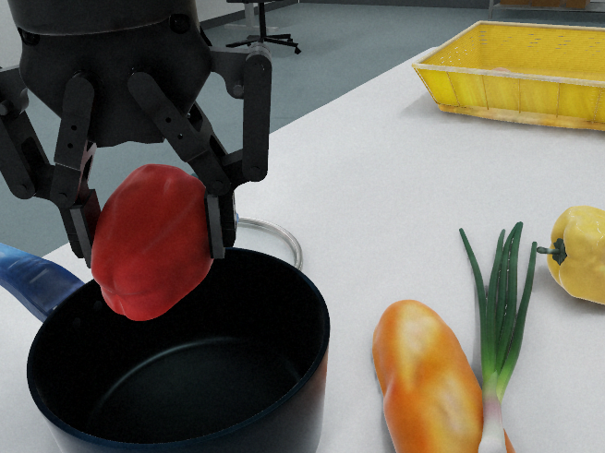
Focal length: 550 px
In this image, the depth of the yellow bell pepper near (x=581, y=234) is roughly 0.426 metres.
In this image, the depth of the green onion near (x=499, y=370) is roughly 0.362 metres.
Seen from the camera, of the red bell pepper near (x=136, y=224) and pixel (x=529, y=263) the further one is pixel (x=529, y=263).
